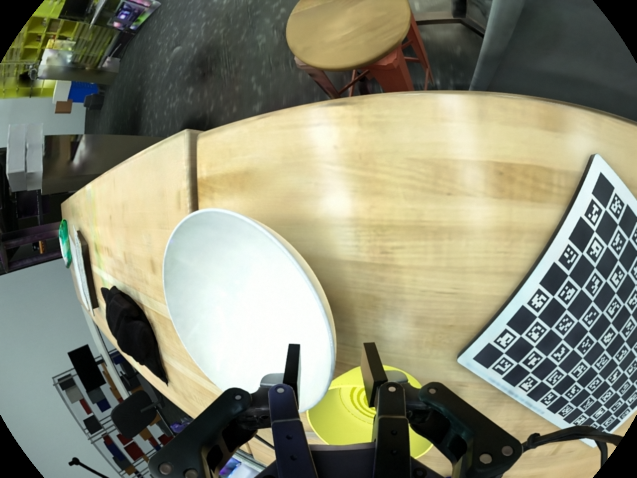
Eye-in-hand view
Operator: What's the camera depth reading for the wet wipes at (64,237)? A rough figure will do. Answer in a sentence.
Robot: It's roughly 78 cm from the lens.
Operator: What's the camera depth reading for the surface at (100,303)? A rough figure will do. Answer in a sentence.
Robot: It's roughly 65 cm from the lens.
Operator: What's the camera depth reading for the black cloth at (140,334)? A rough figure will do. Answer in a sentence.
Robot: It's roughly 38 cm from the lens.
